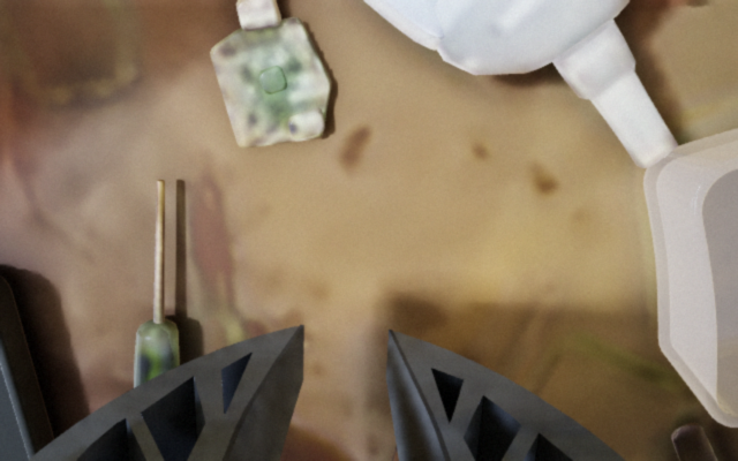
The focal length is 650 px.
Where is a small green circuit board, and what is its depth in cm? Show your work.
Location: (277, 63)
Endpoints: (220, 87), (319, 57)
Size in pixels = sqrt((319 - 220)^2 + (87 - 57)^2) = 103 px
Real size ≈ 2.1 cm
Depth = focal length * real size / size in pixels = 650 * 2.1 / 103 = 13.3 cm
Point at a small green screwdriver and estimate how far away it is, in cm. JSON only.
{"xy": [160, 349], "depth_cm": 13.8}
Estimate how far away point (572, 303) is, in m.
0.15
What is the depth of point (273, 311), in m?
0.15
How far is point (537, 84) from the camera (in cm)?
13.7
